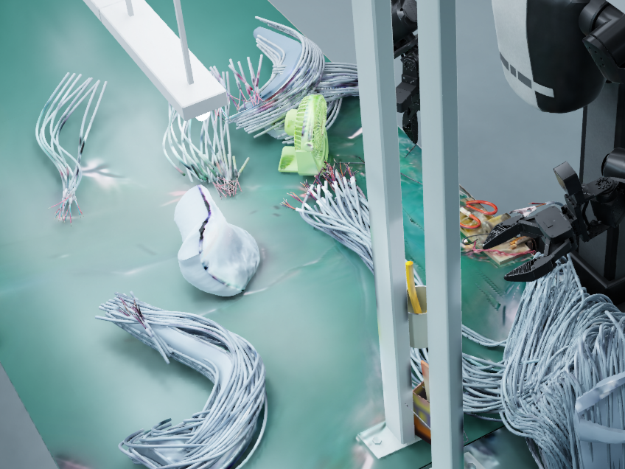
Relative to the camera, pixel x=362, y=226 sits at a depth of 311cm.
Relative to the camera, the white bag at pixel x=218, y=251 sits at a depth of 299cm.
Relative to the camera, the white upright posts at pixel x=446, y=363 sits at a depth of 236cm.
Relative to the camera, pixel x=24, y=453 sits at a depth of 377cm.
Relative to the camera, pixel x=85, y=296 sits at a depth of 307cm.
